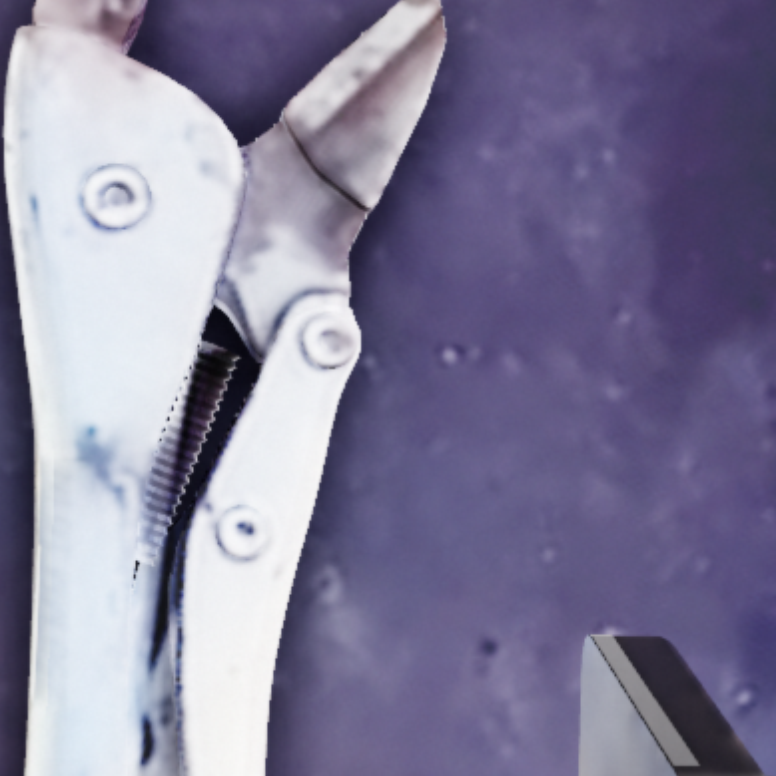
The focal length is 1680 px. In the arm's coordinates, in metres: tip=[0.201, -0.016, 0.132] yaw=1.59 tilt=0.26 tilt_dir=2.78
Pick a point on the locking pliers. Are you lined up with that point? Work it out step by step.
Locking pliers: pixel (266, 220)
Going straight down, the gripper lands at: (222, 686)
Gap right in the image ≈ 0.006 m
Gap up in the image ≈ 0.070 m
Image right, in the arm's axes = (cos(yaw), sin(yaw)) = (cos(1.59), sin(1.59)) = (-0.019, 1.000)
Image up, in the arm's axes = (-sin(yaw), cos(yaw)) = (-1.000, -0.019)
Move = gap right × image right + gap up × image up = 0.006 × (-0.019, 1.000) + 0.070 × (-1.000, -0.019) = (-0.070, 0.005) m
New position = tip + move = (0.201, -0.016) + (-0.070, 0.005) = (0.131, -0.011) m
Distance to move = √((-0.070)² + 0.005²) = 0.070 m
Lined up (within 0.02 m)? 0.070 ≥ 0.02, so no
